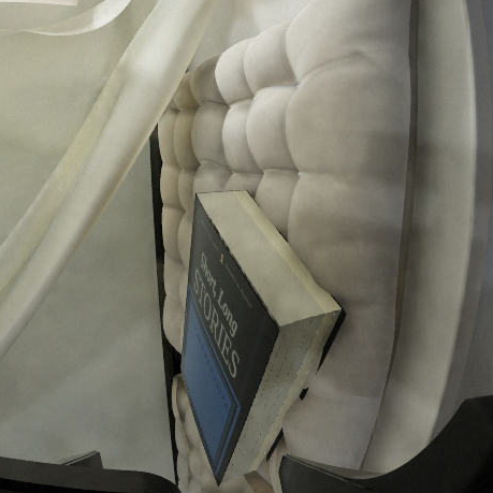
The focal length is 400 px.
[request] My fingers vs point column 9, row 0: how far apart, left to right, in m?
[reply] 0.158 metres to the left.
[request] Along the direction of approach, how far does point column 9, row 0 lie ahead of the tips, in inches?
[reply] 9.1 inches.
